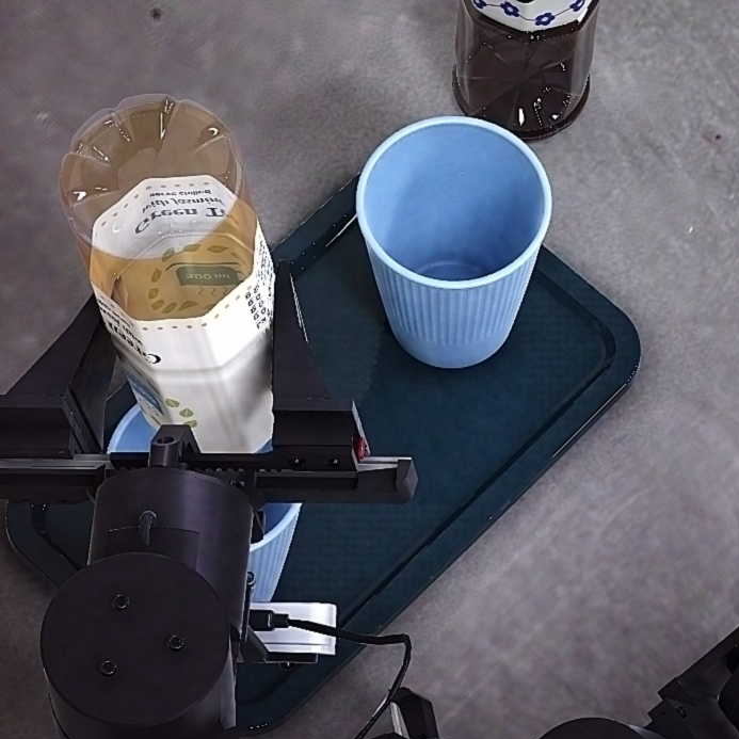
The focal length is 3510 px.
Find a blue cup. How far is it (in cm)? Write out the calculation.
Position in the image: (448, 213)
Endpoints: (372, 265), (551, 212)
Size in the image = sqrt((551 - 372)^2 + (265 - 212)^2) = 187 px
Real size: about 7.9 cm
Distance = focal length * real size / size in the image = 3510 * 7.9 / 187 = 148.3 cm
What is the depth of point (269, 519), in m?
1.50
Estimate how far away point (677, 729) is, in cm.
128.8
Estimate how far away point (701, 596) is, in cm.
152.9
